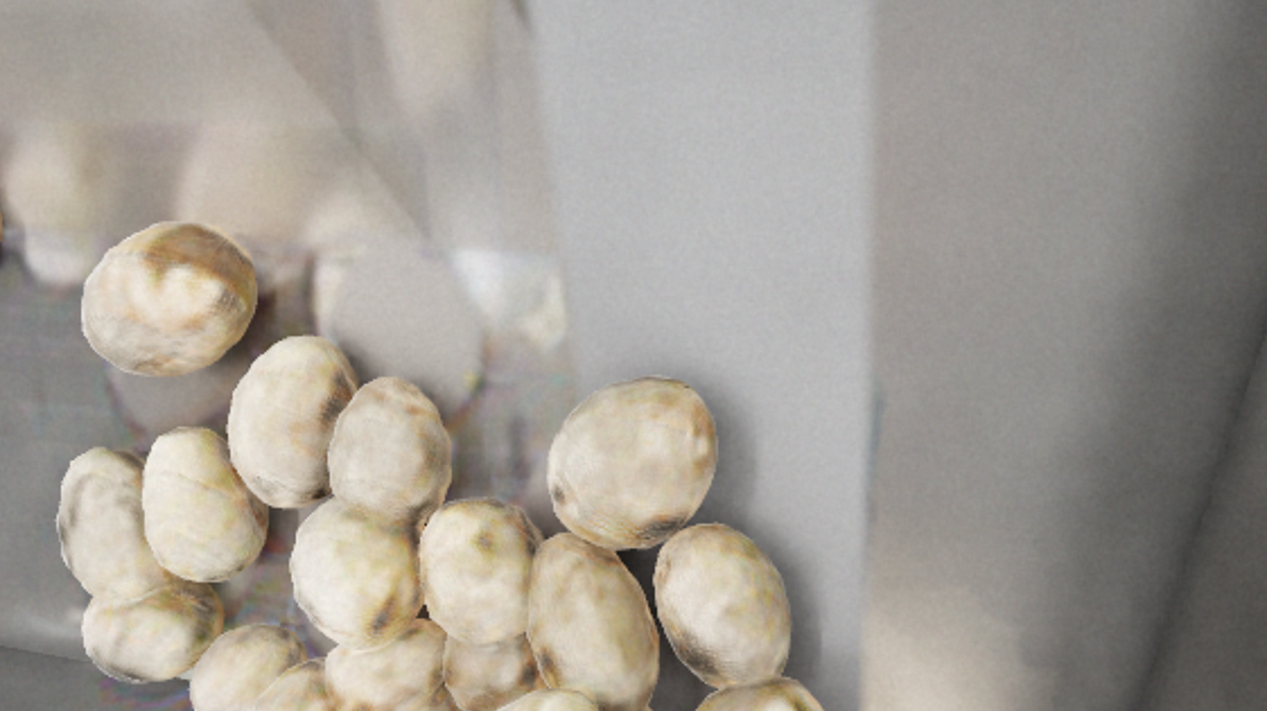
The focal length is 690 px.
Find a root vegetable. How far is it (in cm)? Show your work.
Pixel: (619, 481)
Opposite edges: (549, 469), (717, 456)
Size in the image = sqrt((717 - 549)^2 + (469 - 456)^2) = 169 px
Actual size: about 4.8 cm
Distance = focal length * actual size / size in the image = 690 * 4.8 / 169 = 19.6 cm
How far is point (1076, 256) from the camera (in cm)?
18.1
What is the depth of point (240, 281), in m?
0.206
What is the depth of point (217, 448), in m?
0.241
